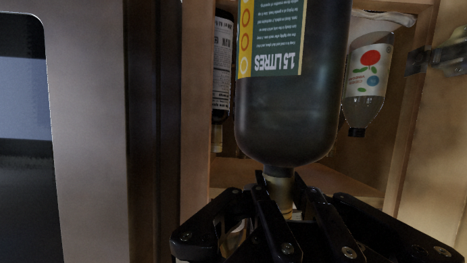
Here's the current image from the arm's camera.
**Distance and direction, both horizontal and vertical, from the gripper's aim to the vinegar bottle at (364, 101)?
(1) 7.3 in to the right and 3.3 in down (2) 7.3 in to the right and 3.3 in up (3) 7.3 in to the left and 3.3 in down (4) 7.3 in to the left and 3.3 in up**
2

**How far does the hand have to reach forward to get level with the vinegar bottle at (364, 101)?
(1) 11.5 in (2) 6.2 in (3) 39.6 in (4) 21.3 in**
2

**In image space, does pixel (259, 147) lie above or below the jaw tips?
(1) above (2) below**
1

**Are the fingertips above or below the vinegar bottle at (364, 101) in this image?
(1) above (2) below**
2

